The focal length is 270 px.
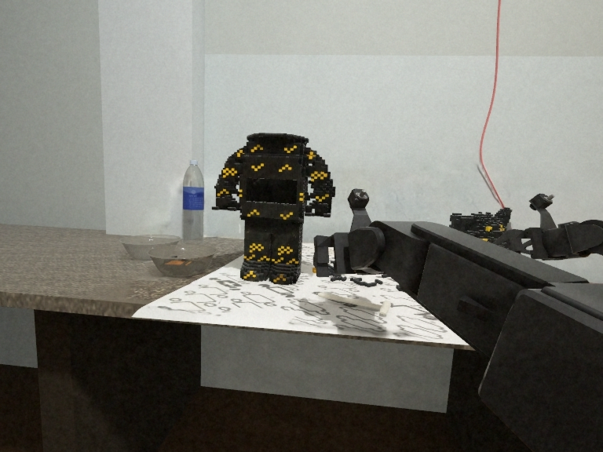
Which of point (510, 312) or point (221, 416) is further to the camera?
point (221, 416)

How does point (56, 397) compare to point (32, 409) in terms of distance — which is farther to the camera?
point (32, 409)

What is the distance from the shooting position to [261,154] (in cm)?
63.2

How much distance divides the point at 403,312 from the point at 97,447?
89.4 centimetres

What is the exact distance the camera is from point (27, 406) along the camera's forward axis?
1186 millimetres

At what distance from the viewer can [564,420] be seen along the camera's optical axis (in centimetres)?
13.1

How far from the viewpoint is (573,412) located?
0.128m

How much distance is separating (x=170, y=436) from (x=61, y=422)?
1.785ft

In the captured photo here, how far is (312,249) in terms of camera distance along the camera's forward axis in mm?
1072

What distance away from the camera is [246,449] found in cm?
103.6

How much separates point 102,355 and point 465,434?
1314 mm

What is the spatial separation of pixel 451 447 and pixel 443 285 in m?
1.271

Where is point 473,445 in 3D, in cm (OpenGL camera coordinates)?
(63.9, -81.3, -100.6)

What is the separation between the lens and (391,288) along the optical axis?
65.1cm

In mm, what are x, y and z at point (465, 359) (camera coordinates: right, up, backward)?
(665, -540, -1102)

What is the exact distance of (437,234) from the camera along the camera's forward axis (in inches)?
10.42

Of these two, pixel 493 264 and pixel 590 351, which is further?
pixel 493 264

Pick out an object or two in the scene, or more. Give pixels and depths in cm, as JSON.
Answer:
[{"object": "clear bowl", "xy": [194, 259], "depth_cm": 64.5}, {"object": "clear water bottle", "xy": [191, 182], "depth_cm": 102.6}, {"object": "long cream handle", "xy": [387, 303], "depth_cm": 52.0}]
